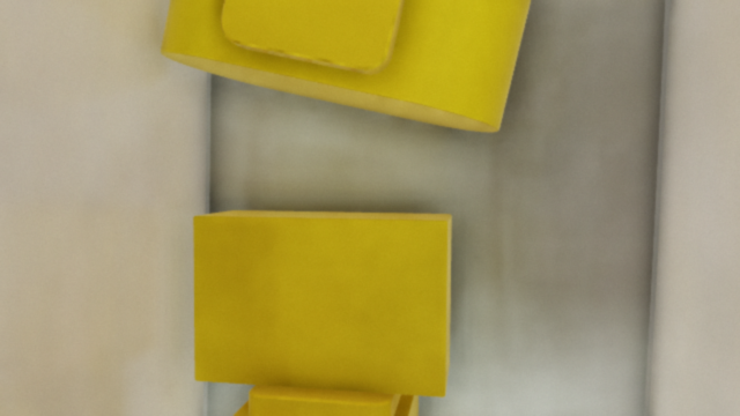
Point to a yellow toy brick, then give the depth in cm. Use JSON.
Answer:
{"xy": [325, 280], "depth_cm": 11.3}

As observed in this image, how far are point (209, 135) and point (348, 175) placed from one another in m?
0.034

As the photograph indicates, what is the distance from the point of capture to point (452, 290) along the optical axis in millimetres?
134

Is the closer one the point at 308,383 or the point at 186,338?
the point at 308,383

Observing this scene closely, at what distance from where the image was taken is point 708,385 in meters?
0.098

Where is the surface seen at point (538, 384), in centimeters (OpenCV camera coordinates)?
(3.6, 3.8, 13.2)

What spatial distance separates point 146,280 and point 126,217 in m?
0.014

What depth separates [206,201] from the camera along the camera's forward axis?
0.142 meters

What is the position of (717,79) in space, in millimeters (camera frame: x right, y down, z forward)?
(56, -21, 98)

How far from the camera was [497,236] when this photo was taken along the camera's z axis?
0.131 meters

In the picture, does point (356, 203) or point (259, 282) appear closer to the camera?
point (259, 282)

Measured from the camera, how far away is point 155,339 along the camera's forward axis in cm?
12.2

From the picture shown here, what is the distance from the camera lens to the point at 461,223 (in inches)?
5.22

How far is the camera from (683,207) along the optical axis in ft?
0.369

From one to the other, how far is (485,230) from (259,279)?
0.160 feet

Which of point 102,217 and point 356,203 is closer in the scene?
point 102,217

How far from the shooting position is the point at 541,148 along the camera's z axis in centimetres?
12.9

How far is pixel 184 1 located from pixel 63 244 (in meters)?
0.043
